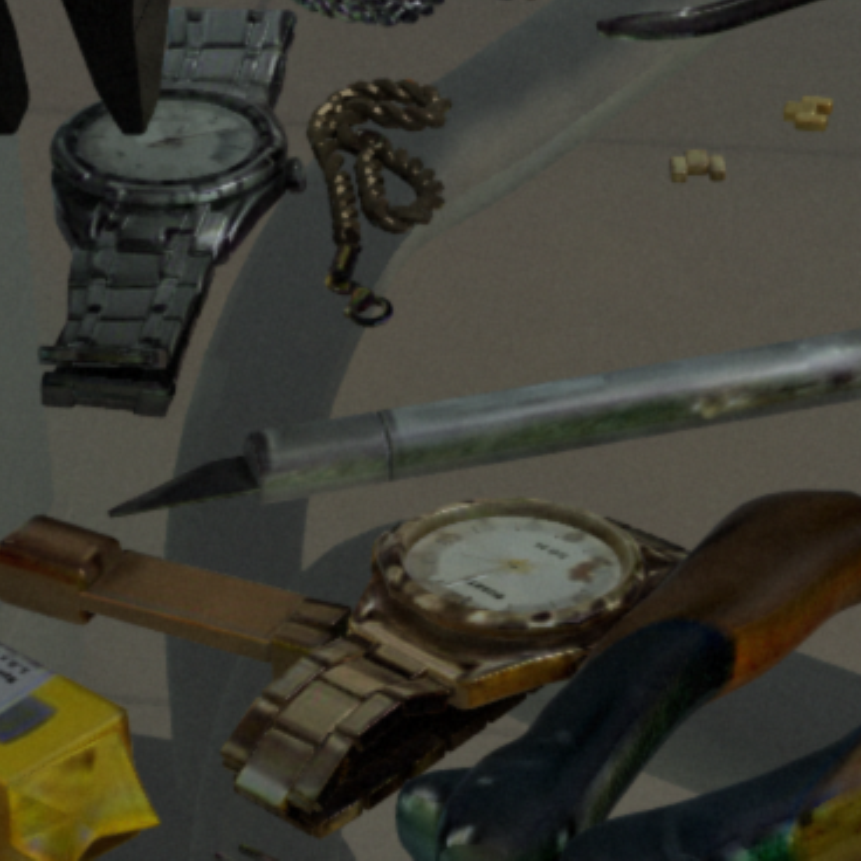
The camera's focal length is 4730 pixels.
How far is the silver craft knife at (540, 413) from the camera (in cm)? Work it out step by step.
Real size ≈ 1.2 cm
Edge pixels: (535, 384), (547, 453)
Apparent size = sqrt((547 - 535)^2 + (453 - 384)^2) = 70 px
Distance from the camera = focal length * real size / apparent size = 4730 * 1.2 / 70 = 81.1 cm
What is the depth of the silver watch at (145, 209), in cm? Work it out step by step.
Real size ≈ 3.9 cm
Edge pixels: (54, 204), (261, 216)
Apparent size = sqrt((261 - 54)^2 + (216 - 204)^2) = 207 px
Distance from the camera = focal length * real size / apparent size = 4730 * 3.9 / 207 = 89.1 cm
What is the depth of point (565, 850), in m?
0.698
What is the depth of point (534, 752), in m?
0.717
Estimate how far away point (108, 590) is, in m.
0.786
